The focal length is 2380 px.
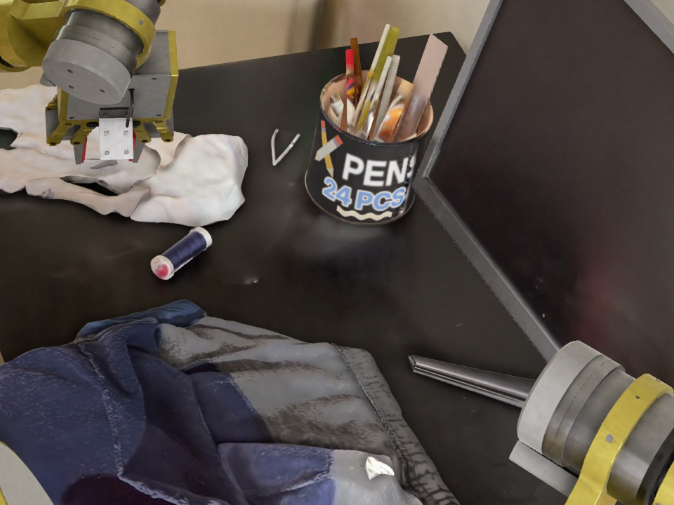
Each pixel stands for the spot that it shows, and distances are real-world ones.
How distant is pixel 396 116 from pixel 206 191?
0.595 feet

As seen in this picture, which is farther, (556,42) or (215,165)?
(215,165)

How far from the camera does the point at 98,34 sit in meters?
1.679

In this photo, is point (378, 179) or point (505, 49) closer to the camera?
point (505, 49)

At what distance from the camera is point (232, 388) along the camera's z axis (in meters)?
1.928

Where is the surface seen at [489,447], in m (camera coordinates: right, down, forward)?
(0.125, 0.160, 1.950)

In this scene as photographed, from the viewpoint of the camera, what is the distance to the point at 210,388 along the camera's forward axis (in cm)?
192.5

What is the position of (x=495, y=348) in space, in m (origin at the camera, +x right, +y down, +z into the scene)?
(0.135, 0.083, 2.035)

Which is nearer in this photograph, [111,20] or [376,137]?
[111,20]

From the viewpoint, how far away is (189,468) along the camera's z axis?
6.095 ft

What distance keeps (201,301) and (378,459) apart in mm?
252

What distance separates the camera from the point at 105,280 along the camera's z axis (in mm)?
2037

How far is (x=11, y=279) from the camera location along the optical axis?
2024mm

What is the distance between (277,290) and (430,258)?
0.483 feet

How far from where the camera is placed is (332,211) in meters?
2.129

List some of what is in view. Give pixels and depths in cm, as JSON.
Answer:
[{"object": "white pen", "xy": [375, 102], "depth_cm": 212.2}, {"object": "navy thread spool", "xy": [161, 268], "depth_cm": 203.8}]

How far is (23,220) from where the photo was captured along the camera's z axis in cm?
207.9

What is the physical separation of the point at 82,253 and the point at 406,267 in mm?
284
